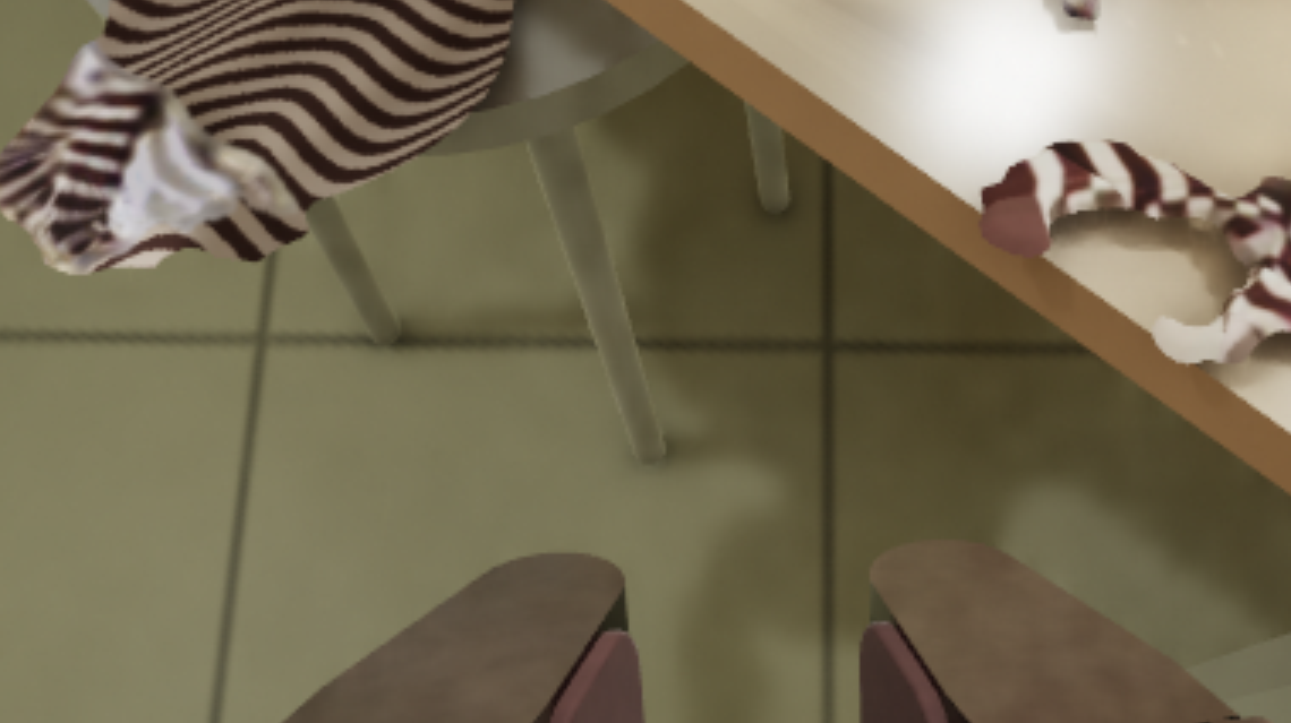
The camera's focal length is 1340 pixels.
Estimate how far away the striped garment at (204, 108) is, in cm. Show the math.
Real size ≈ 15.5 cm
Endpoints: (40, 108), (474, 108)
Size in the image = 474 − 40 = 434 px
Distance = focal length × real size ÷ size in the image = 1340 × 15.5 ÷ 434 = 47.9 cm
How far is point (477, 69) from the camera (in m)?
0.505
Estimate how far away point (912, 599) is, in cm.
17.3
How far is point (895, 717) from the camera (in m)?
0.164
